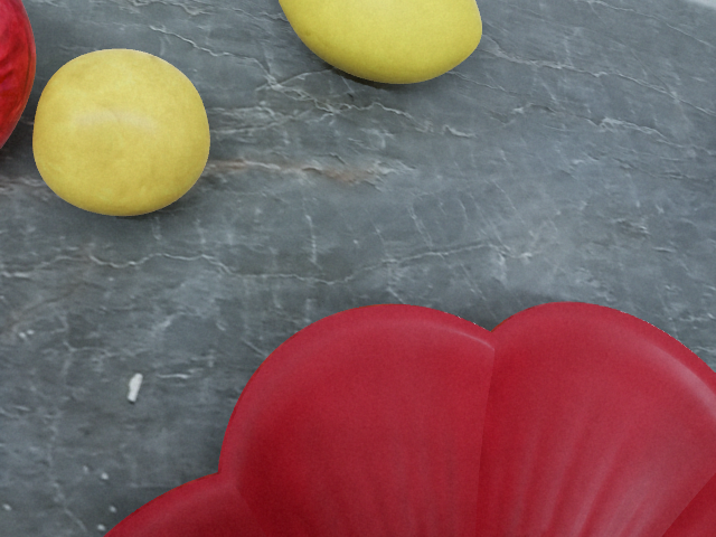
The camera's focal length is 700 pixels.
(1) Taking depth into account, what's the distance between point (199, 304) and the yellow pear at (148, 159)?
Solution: Approximately 5.2 cm
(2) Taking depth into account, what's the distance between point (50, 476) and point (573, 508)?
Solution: Approximately 15.7 cm
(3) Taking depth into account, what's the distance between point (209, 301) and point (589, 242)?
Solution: Approximately 17.0 cm
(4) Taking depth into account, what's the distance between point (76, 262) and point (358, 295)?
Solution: Approximately 9.8 cm
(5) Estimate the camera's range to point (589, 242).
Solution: Approximately 31.0 cm
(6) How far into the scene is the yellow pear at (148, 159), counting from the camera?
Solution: Approximately 21.6 cm
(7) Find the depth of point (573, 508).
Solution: Approximately 22.3 cm
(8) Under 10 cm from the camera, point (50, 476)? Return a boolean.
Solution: False
